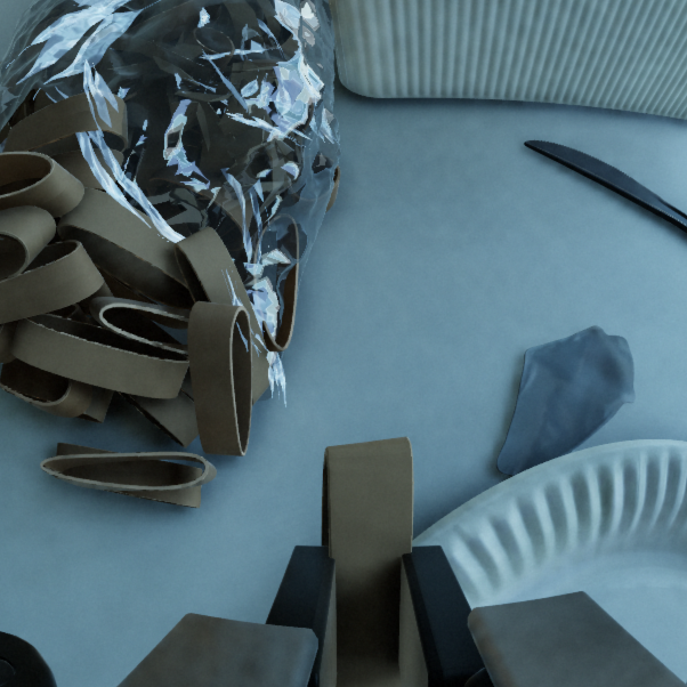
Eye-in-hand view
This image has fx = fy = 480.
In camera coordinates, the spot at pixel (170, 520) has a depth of 0.144m.
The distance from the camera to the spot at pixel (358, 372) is 0.164m.
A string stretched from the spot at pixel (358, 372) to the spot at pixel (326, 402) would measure 0.015m.
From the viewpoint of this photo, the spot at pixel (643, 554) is 0.130m away.
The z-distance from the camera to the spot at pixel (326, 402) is 0.160m.
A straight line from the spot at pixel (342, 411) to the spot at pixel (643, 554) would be 0.116m long.
